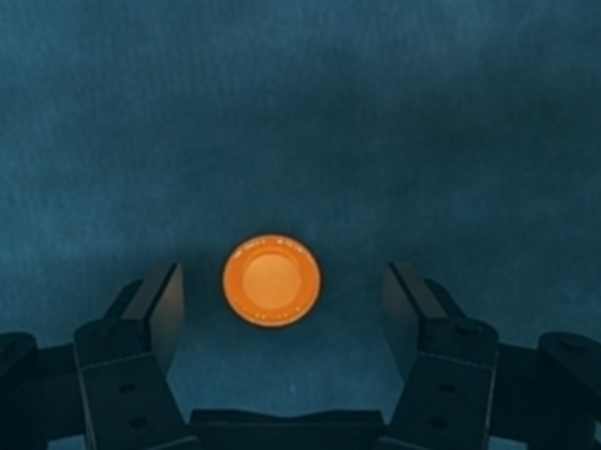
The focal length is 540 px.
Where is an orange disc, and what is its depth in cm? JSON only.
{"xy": [263, 298], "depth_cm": 16.7}
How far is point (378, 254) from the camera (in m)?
0.173
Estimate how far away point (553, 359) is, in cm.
10.0
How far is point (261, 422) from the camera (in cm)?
8.6
